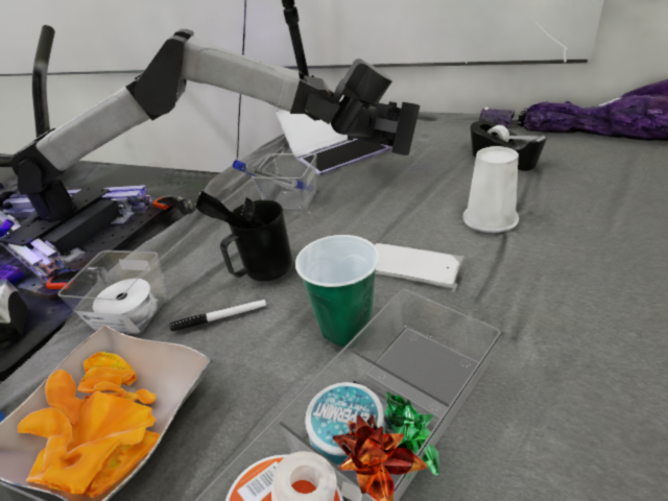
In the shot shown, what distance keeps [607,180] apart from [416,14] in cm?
58.3

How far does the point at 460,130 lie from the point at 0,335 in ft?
3.23

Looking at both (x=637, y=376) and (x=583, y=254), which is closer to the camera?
(x=637, y=376)

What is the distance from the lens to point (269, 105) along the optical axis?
1.34 metres

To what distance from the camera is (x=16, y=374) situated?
584 mm

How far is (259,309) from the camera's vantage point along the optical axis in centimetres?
62.8

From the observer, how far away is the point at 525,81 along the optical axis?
1034 mm

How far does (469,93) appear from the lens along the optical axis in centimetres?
109.7

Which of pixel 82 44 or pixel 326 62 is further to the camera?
pixel 82 44

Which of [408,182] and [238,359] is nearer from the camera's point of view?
[238,359]

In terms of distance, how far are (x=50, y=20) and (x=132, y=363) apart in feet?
4.88

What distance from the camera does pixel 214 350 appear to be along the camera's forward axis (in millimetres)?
573

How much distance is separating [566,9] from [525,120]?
23.2 cm

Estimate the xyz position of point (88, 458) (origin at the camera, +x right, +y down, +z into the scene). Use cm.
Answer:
(-22.2, 18.8, 39.0)

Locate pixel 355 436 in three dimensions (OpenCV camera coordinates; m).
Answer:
(0.018, 0.160, 0.371)

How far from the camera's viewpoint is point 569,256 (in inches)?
25.25

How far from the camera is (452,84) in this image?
3.607 ft
